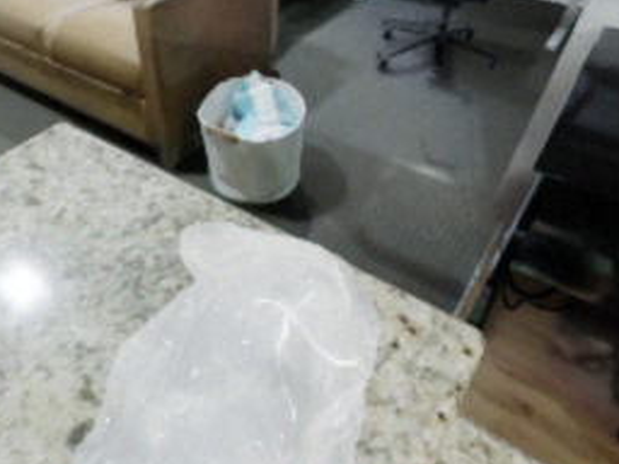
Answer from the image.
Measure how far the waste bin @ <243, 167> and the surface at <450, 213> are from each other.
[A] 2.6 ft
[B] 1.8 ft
[A]
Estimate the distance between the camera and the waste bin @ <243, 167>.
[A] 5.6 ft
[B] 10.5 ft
[A]
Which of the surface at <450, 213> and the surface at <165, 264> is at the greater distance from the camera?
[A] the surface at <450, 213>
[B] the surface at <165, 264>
[A]
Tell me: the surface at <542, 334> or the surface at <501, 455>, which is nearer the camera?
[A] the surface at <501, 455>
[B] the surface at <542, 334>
[A]
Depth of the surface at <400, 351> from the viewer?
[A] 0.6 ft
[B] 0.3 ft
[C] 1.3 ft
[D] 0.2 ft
[C]
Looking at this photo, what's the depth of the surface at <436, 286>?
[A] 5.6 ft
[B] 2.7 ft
[A]
